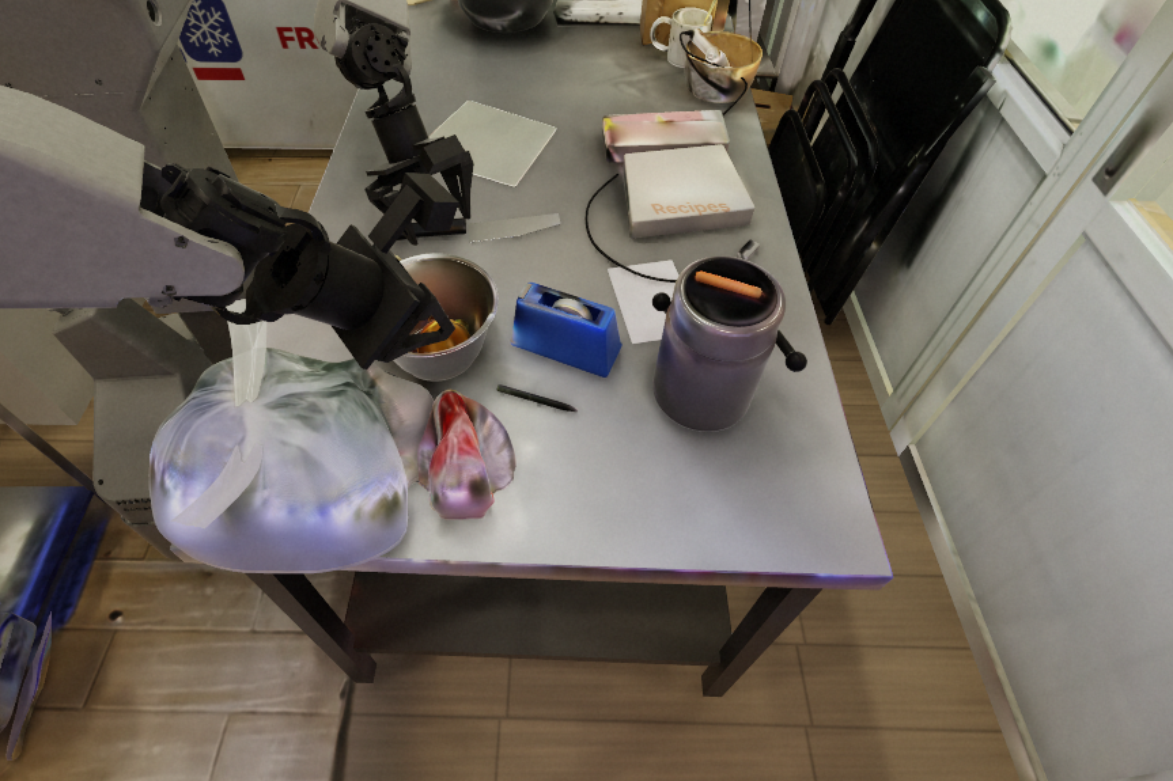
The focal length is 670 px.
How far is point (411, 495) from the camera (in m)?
0.80
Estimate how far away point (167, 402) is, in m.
1.32
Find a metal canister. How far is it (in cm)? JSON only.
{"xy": [734, 319], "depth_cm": 71.1}
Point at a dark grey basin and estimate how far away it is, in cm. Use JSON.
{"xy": [503, 14], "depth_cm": 146.5}
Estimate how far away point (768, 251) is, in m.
1.07
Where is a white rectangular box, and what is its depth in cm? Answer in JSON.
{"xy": [708, 174], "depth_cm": 113.0}
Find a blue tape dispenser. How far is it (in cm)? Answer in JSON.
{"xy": [548, 321], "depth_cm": 88.4}
